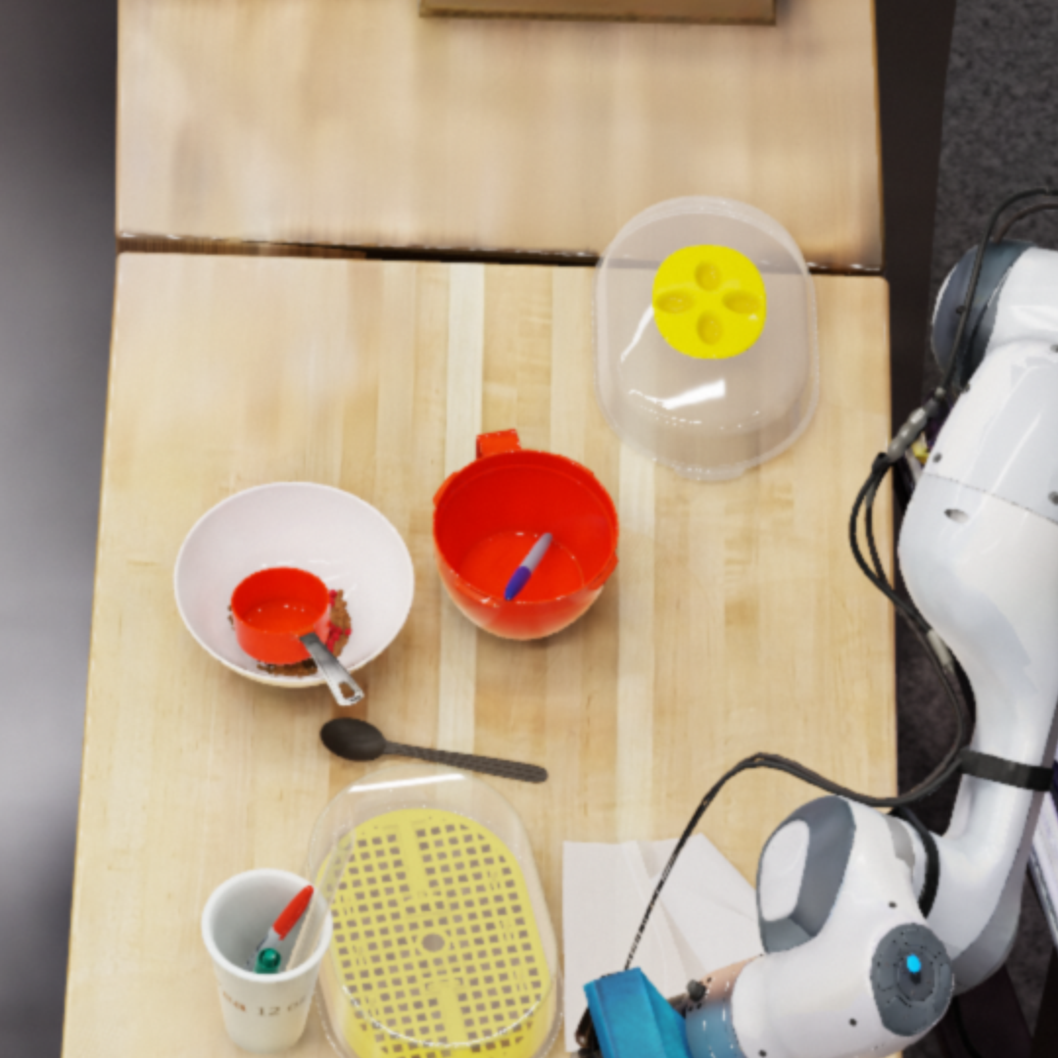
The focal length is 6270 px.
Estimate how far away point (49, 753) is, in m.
5.71
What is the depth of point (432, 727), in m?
4.60
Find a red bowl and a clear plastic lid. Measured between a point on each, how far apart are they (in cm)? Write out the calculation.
Red bowl: pixel (502, 473), depth ≈ 464.3 cm
Clear plastic lid: pixel (714, 367), depth ≈ 470.6 cm
Offset in the image plane ≈ 18.2 cm
Depth offset = 470.6 − 464.3 = 6.3 cm
Total distance = √(offset in the image plane² + depth offset²) = √(18.2² + 6.3²) = 19.3 cm
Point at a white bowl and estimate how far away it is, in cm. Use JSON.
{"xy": [377, 575], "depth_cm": 461.3}
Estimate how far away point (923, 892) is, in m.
4.04
